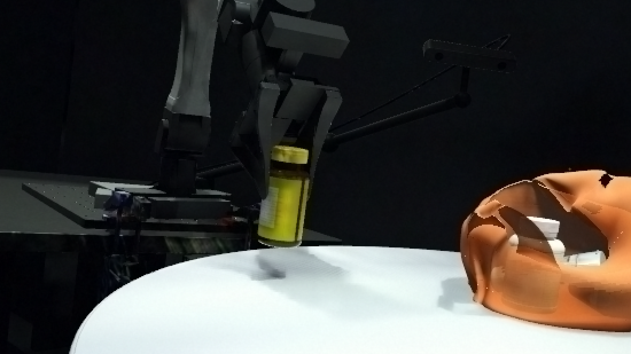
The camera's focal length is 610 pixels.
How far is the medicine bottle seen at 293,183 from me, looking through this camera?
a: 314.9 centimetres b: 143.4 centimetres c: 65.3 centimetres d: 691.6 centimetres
c
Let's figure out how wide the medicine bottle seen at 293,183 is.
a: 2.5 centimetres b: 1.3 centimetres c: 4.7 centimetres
c
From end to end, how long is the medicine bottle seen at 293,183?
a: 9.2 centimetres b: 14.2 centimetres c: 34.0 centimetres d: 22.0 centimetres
a
